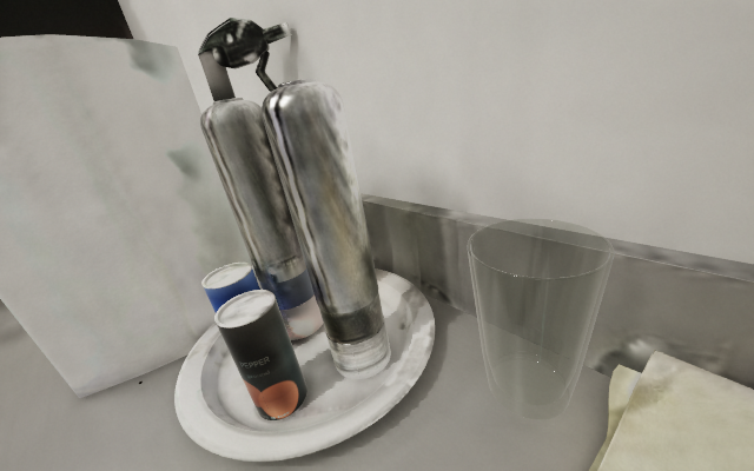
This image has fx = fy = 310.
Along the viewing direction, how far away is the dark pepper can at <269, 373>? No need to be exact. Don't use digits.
Twenty-one centimetres
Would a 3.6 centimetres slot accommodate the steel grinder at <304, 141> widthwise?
No
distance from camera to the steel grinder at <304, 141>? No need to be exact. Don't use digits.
Eighteen centimetres
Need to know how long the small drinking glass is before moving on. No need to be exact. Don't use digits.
Thirteen centimetres
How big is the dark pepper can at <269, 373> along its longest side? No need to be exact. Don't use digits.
Ten centimetres
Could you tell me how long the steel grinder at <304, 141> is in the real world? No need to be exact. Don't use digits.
Twenty-one centimetres
